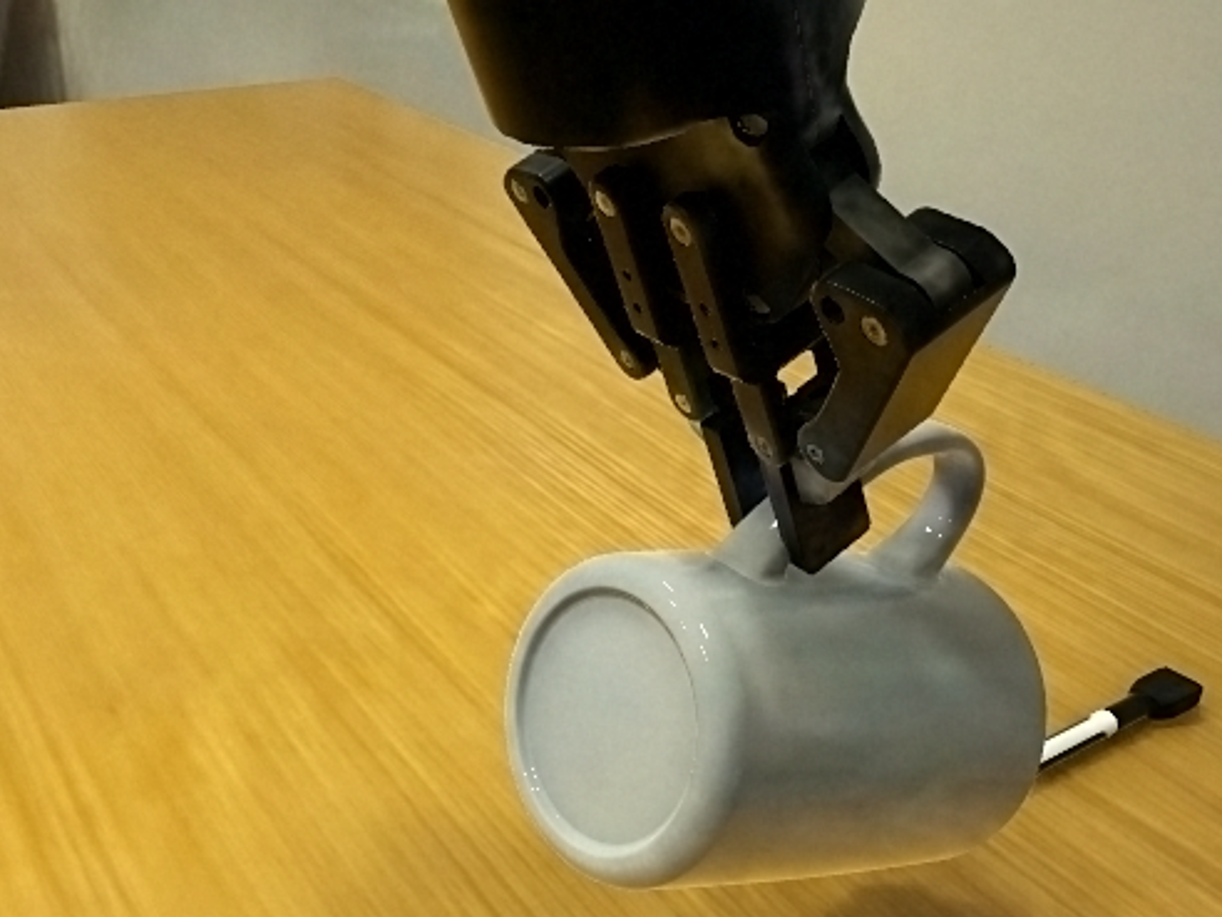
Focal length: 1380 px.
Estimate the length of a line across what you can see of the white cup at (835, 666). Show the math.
Actual size ≈ 14.2 cm
Edges: (509, 755), (1018, 617)
Size in pixels = √((1018 - 509)² + (755 - 617)²) = 527 px
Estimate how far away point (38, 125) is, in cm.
141.1
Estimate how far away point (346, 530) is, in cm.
66.3
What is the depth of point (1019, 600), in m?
0.610
